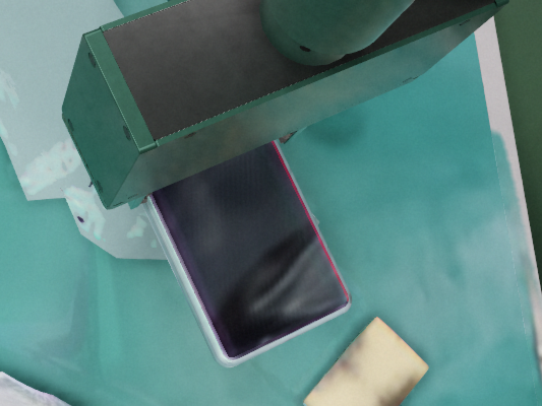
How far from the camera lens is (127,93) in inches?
13.67

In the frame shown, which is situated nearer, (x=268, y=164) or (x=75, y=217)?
(x=268, y=164)

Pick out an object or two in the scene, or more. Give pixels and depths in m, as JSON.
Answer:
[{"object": "dark rectangular slab", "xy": [269, 245], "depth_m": 0.529}]

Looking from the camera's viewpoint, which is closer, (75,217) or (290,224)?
(290,224)

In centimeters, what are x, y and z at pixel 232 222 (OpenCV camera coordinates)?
(-1.9, 1.0, 52.6)

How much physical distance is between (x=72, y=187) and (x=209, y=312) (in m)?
0.135

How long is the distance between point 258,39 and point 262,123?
0.042m

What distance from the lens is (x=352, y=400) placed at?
60.0cm

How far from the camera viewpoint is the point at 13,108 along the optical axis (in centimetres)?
60.0

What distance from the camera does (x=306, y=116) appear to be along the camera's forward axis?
16.90 inches

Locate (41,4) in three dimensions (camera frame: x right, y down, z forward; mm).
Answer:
(-130, -112, 613)

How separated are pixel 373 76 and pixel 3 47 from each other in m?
0.272

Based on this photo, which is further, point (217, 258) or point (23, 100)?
point (23, 100)

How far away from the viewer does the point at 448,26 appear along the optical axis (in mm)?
385

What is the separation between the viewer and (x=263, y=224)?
531 millimetres

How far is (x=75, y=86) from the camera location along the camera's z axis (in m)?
0.386

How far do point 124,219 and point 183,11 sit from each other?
25.9 centimetres

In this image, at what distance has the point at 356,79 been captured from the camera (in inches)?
15.78
